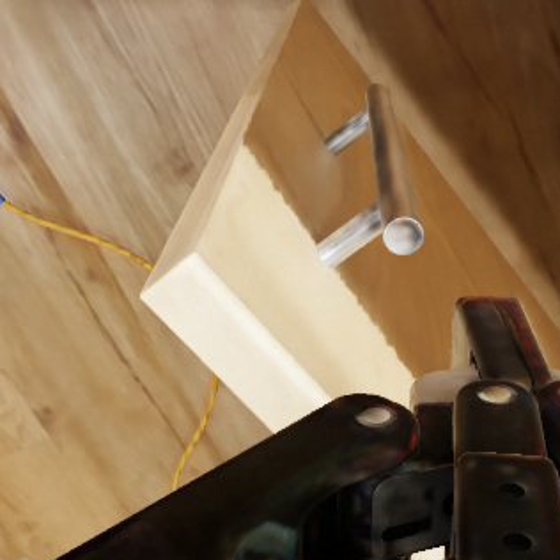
Q1. Which is the closer one to the gripper tips, the surface at (438, 289) or the surface at (332, 321)? Tell me briefly.
A1. The nearer one: the surface at (332, 321).

Q2. L/R offset to the surface at (362, 334) from the tips, in m? Tell me briefly.
A2. Close to 0.021 m to the left.

Q3. Guess how far the surface at (362, 334) is from the lens. (Unit: m) Tell me briefly.
A3. 0.268 m or so.

